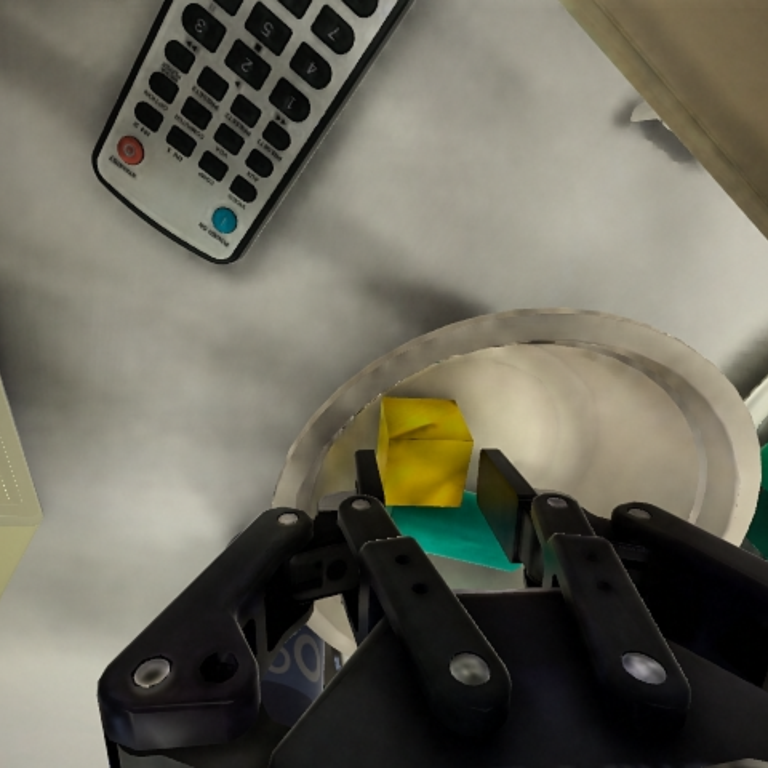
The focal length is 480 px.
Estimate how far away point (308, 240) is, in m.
0.168
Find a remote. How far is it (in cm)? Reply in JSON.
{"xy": [184, 112], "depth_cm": 13.0}
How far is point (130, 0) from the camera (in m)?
0.137
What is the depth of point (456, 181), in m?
0.161
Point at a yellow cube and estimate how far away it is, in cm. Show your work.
Location: (440, 461)
Opposite edges: (422, 505), (426, 398)
Size in pixels = √((426 − 422)² + (505 − 398)²) = 107 px
Actual size ≈ 4.0 cm
Distance from the camera = focal length × actual size / size in pixels = 480 × 4.0 / 107 = 17.9 cm
